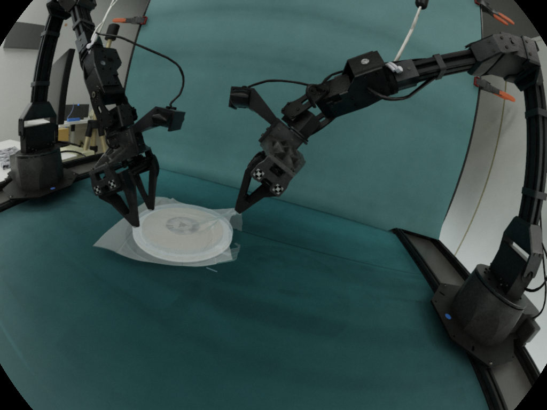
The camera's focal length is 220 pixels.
The spot at (268, 206) or the spot at (351, 96): which one is nearer the camera?
the spot at (351, 96)
The spot at (277, 270) or the spot at (123, 273): which one is nearer the camera?
the spot at (123, 273)
The spot at (202, 293) or the spot at (473, 103): which one is nearer the camera?
the spot at (202, 293)
Estimate the camera's range to the spot at (120, 304).
18.3cm
Straight-line distance, the spot at (268, 206) to the spot at (120, 304)?
42.0cm
